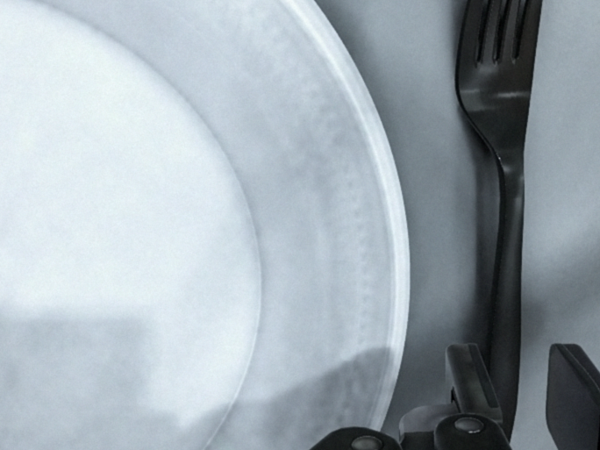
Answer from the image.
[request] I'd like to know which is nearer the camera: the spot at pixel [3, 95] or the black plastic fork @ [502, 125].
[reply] The spot at pixel [3, 95].
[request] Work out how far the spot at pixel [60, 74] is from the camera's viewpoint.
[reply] About 17.2 cm.
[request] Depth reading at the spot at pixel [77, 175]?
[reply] About 17.9 cm.
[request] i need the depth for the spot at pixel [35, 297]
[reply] About 18.2 cm.
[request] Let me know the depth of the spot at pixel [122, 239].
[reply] About 18.5 cm.
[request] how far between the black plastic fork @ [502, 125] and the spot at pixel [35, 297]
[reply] About 14.1 cm.
